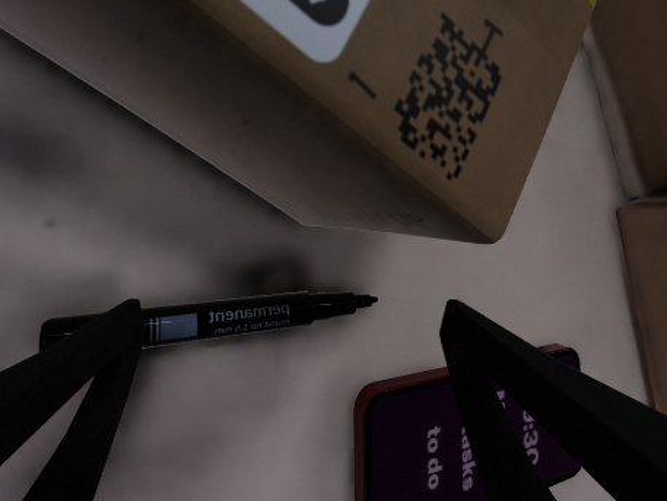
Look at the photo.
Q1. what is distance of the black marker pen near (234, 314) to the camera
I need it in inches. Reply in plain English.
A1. The depth of the black marker pen near (234, 314) is 5.8 in.

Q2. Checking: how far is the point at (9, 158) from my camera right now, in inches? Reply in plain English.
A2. From the viewpoint of this photo, the point at (9, 158) is 4.5 in away.

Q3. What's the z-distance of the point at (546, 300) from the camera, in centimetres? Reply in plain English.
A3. The camera sees the point at (546, 300) at a depth of 26.0 cm.

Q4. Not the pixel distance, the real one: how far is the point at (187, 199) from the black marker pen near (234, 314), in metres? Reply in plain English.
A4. In the real scene, the point at (187, 199) and the black marker pen near (234, 314) are separated by 0.050 m, point to point.

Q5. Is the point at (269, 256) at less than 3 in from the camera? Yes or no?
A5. No.

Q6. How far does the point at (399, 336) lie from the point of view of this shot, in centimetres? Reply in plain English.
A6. The point at (399, 336) lies at roughly 20.6 cm from the camera.

